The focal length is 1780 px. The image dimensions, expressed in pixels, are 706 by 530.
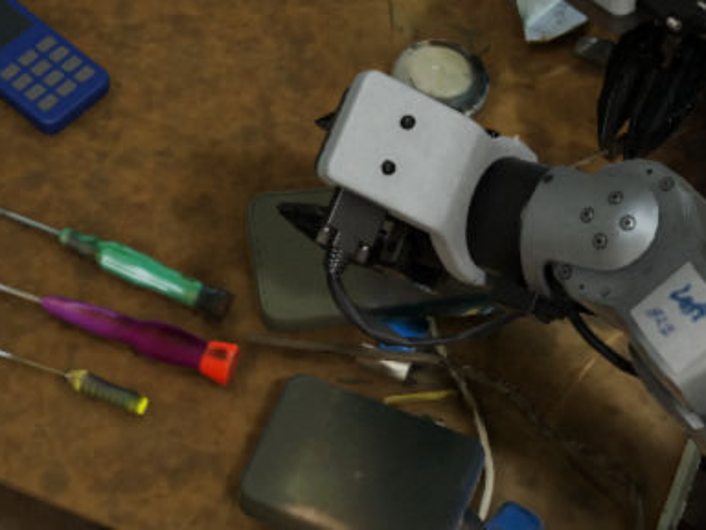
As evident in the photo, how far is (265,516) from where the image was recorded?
33.10 inches

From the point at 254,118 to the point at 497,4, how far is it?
16.5 centimetres

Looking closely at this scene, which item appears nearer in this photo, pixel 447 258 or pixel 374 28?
pixel 447 258

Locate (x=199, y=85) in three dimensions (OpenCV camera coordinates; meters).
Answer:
(-0.086, -0.100, 0.991)

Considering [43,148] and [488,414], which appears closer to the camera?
[488,414]

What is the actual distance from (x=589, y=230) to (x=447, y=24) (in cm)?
36.6

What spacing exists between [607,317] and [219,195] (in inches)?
12.57

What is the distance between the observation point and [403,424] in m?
0.855

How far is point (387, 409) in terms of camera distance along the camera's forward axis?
2.817ft

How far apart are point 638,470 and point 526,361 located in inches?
3.12

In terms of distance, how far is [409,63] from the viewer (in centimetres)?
98.8

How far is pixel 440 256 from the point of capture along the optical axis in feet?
2.409

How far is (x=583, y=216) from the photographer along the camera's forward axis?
686 mm

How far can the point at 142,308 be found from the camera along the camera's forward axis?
2.992ft

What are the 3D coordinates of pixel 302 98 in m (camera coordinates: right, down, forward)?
(-0.028, -0.093, 0.990)

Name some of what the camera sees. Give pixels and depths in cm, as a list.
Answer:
- white cable (464, 389): 88.9 cm
- purple screwdriver (206, 354): 87.8 cm
- small screwdriver (81, 376): 87.6 cm
- green handled screwdriver (162, 278): 90.4 cm

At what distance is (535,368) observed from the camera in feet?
2.978

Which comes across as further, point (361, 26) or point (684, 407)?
point (361, 26)
